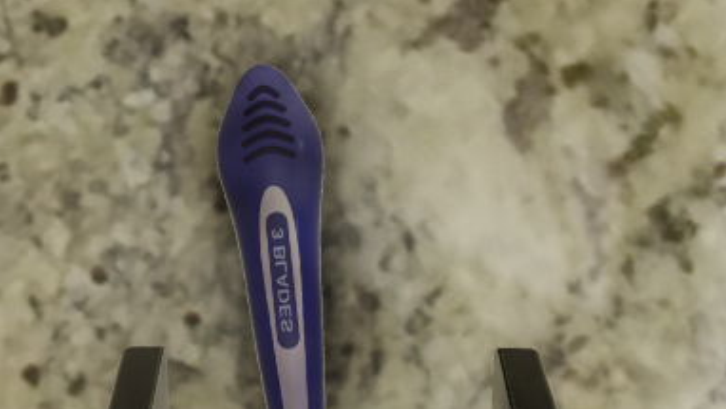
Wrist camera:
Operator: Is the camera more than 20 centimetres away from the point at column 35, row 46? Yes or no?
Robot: Yes
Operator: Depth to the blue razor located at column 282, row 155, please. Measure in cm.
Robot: Its depth is about 26 centimetres.
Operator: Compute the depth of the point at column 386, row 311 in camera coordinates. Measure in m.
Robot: Maybe 0.27 metres.
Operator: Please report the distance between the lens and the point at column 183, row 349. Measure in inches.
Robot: That's 11 inches.
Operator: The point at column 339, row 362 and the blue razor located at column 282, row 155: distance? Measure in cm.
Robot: My estimate is 4 centimetres.
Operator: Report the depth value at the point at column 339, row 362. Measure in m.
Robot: Maybe 0.27 metres.
